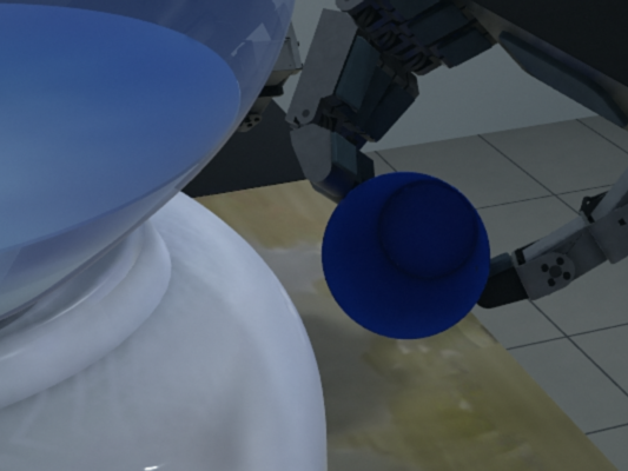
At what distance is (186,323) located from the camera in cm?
36.3

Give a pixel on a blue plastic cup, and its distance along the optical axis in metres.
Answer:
[434, 250], 0.701 metres

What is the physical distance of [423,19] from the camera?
0.61 metres

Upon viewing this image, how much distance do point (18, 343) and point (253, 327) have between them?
72mm

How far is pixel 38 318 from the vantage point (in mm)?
337

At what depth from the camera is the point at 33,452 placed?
11.98 inches

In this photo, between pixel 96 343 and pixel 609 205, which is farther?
pixel 609 205

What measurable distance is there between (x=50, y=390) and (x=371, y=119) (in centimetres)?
35.5

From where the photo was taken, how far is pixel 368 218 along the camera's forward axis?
0.68 m

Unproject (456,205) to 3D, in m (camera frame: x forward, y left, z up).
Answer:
(0.696, -0.078, 0.017)

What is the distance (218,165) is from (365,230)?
73.9 cm

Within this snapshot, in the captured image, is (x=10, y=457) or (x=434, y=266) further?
(x=434, y=266)

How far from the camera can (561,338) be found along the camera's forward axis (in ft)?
8.12

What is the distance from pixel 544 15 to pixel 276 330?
0.758 ft

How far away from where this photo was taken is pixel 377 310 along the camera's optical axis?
63.2cm

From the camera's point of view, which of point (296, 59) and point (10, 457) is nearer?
point (10, 457)

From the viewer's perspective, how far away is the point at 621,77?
0.51 m

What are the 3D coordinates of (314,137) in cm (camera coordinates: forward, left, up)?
(58.7, 0.0, 4.6)
